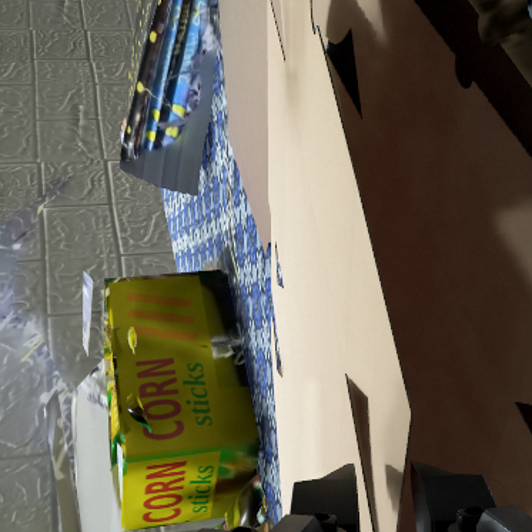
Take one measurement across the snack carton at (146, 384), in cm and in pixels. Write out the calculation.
Actual size ≈ 22.0 cm
Opposite edges: (131, 276), (166, 526)
Size in pixels = √((166 − 131)² + (526 − 276)²) = 252 px
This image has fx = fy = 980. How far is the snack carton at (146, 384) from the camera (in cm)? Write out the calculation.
Distance from the camera = focal length × actual size / size in pixels = 980 × 22.0 / 252 = 85.6 cm
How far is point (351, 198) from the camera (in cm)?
25.5
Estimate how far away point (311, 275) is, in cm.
36.9
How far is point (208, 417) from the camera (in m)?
0.81
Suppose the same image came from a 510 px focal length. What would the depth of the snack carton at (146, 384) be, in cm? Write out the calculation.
Distance from the camera = focal length × actual size / size in pixels = 510 × 22.0 / 252 = 44.5 cm
